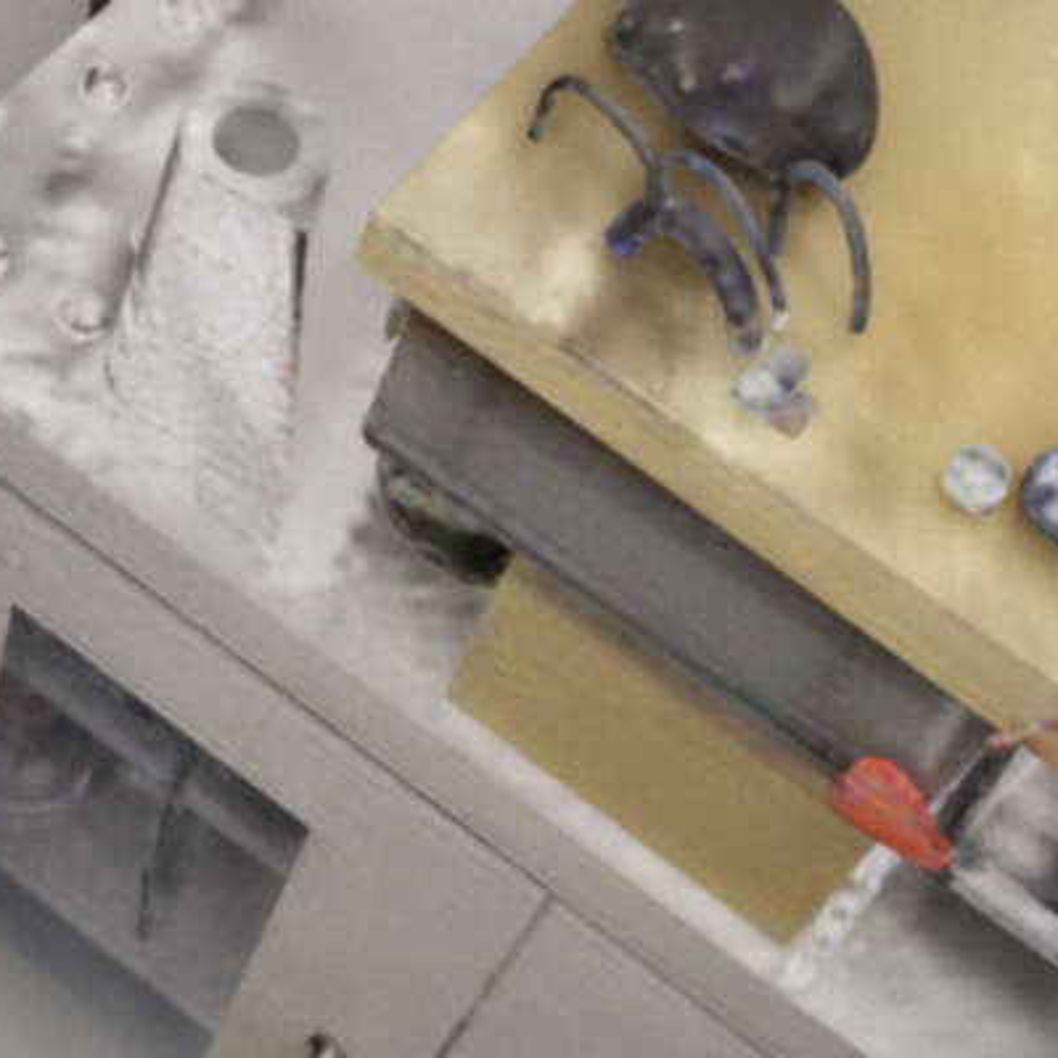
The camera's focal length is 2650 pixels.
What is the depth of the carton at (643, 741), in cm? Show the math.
Real span ~ 18.7 cm
Edge pixels: (481, 621), (838, 887)
Apparent span = sqrt((838 - 481)**2 + (887 - 621)**2) = 445 px
Distance = focal length * real span / apparent span = 2650 * 18.7 / 445 = 111.4 cm
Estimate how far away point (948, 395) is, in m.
0.985
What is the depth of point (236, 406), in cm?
117.1
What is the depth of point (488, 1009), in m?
1.346
